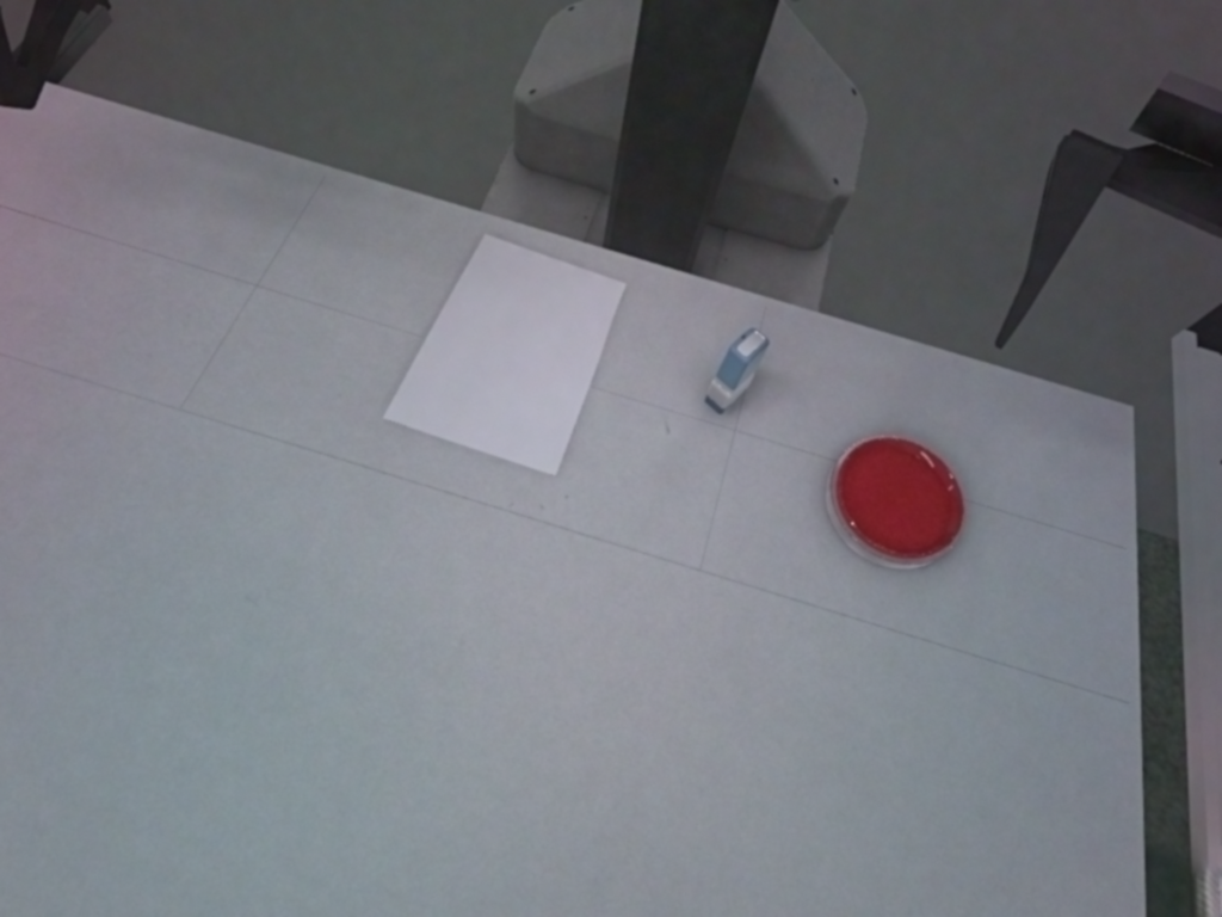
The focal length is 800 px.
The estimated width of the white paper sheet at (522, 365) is 102mm.
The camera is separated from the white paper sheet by 483mm.
